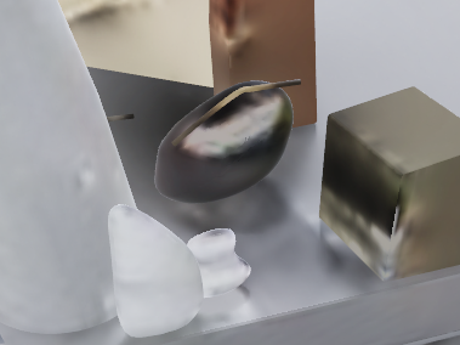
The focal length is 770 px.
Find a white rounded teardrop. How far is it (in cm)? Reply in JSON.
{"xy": [155, 253], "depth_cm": 34.9}
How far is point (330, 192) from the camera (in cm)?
42.7
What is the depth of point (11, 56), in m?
0.31
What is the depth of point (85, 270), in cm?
37.3
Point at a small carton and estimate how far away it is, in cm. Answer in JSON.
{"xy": [401, 168], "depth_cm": 36.4}
